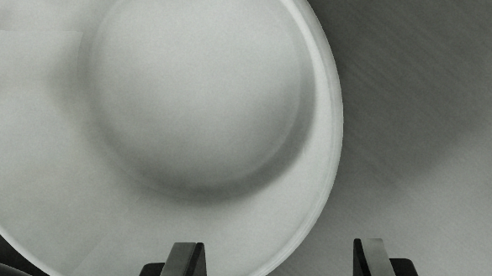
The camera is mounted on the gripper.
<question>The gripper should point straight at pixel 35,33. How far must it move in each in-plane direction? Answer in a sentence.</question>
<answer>8.9 centimetres to the left and 4.9 centimetres up should do it.</answer>
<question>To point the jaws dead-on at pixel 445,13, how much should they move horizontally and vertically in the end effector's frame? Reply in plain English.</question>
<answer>5.9 centimetres to the right and 5.6 centimetres up to line up with pixel 445,13.</answer>
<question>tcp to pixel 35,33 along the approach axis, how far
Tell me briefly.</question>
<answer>Looks like 9.2 centimetres.</answer>
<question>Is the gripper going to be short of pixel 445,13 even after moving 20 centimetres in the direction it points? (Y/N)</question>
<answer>N.</answer>
